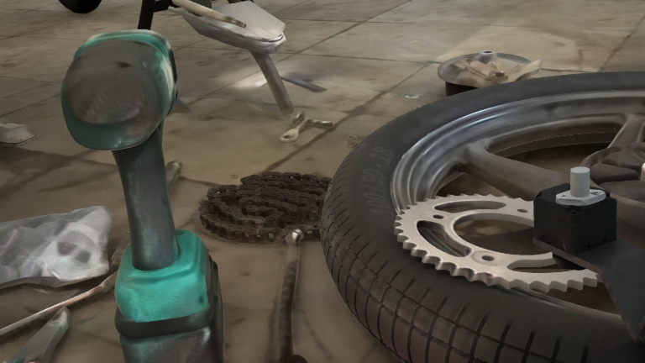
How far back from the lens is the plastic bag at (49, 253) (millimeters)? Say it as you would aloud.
seven hundred three millimetres

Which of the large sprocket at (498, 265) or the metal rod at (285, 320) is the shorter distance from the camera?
the large sprocket

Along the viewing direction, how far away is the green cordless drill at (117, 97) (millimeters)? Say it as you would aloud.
four hundred forty-three millimetres

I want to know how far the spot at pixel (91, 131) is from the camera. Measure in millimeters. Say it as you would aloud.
four hundred fifty-three millimetres

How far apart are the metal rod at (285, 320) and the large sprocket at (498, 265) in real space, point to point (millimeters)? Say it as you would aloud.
one hundred eighty-three millimetres

